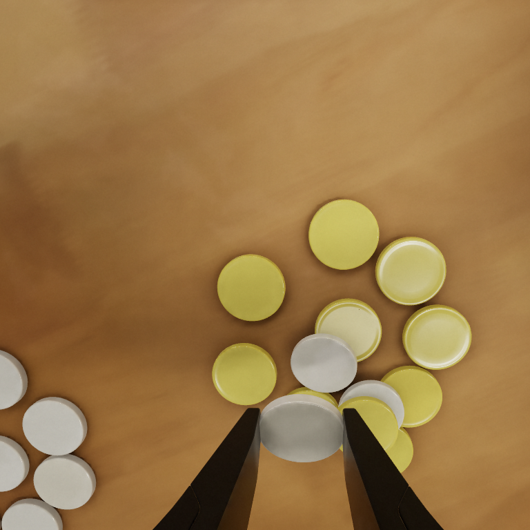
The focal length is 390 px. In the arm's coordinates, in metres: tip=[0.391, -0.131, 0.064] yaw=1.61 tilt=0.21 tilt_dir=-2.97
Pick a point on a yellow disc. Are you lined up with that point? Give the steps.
Yellow disc: at (442, 328)
Spot straight below the gripper: (303, 366)
Gap right in the picture ≈ 0.059 m
Gap up in the picture ≈ 0.018 m
Picture right, in the arm's axes = (cos(yaw), sin(yaw)) = (cos(1.61), sin(1.61)) = (-0.039, 0.999)
Picture up, in the arm's axes = (-sin(yaw), cos(yaw)) = (-0.999, -0.039)
Move = gap right × picture right + gap up × picture up = 0.059 × (-0.039, 0.999) + 0.018 × (-0.999, -0.039) = (-0.020, 0.058) m
Goal = tip + move = (0.391, -0.131) + (-0.020, 0.058) = (0.371, -0.073) m
Distance to move = √((-0.020)² + 0.058²) = 0.061 m
Lined up (within 0.02 m)? 0.061 ≥ 0.02, so no
